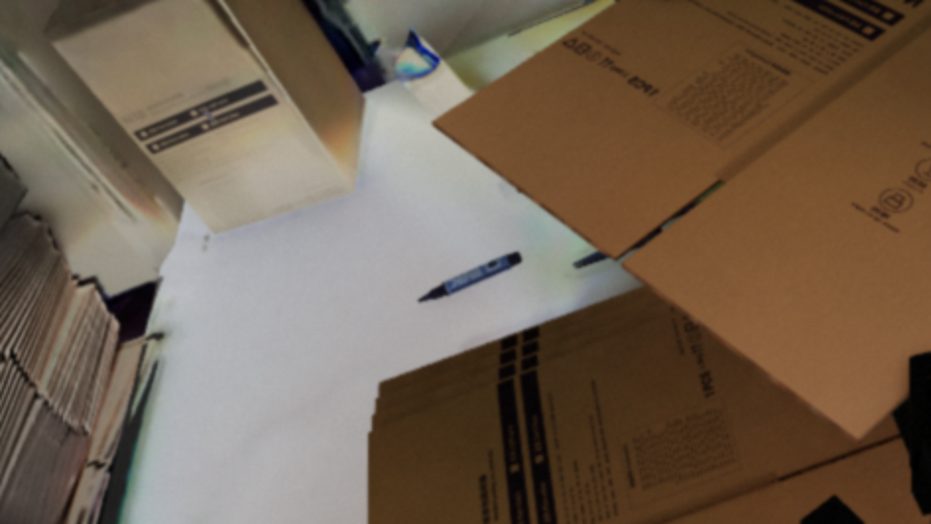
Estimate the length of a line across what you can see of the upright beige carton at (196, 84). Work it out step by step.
Physical size ≈ 26.5 cm
Edge pixels: (126, 130), (310, 12)
Size in the image = √((310 - 126)² + (130 - 12)²) = 219 px
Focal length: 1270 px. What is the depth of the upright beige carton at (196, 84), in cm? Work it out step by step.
Depth = focal length × physical size / size in the image = 1270 × 26.5 / 219 = 153.7 cm
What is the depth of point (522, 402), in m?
1.098
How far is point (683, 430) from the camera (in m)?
1.007
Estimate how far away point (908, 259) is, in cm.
78.3
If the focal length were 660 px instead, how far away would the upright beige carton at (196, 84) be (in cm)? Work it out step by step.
Depth = focal length × physical size / size in the image = 660 × 26.5 / 219 = 79.9 cm
